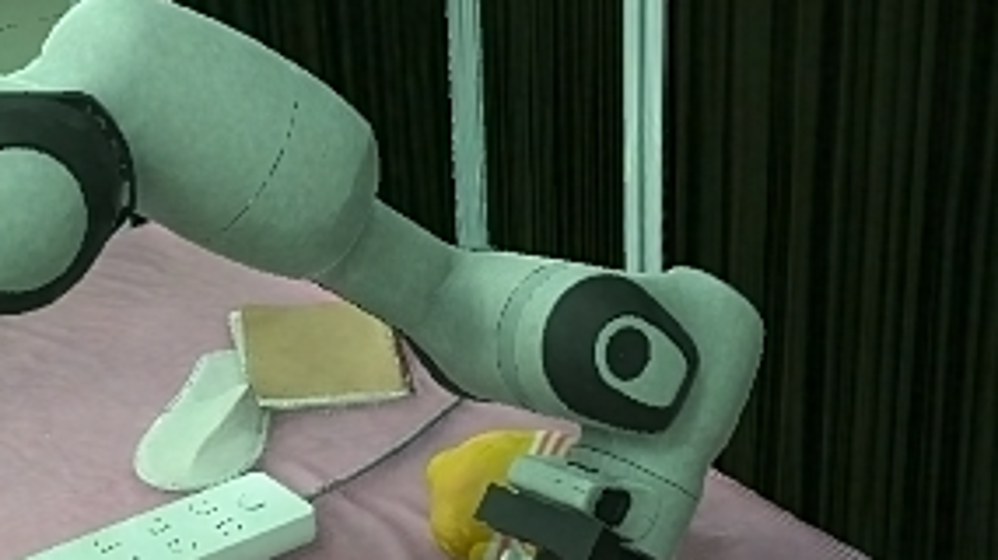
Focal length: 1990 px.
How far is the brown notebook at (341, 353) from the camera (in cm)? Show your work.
Actual span ≈ 15.1 cm
Edges: (242, 358), (402, 350)
Span in the image = √((402 − 242)² + (358 − 350)²) = 160 px
Distance = focal length × actual span ÷ span in the image = 1990 × 15.1 ÷ 160 = 187.8 cm
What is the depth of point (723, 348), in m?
1.238
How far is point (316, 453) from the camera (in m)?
1.740
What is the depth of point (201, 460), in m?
1.701
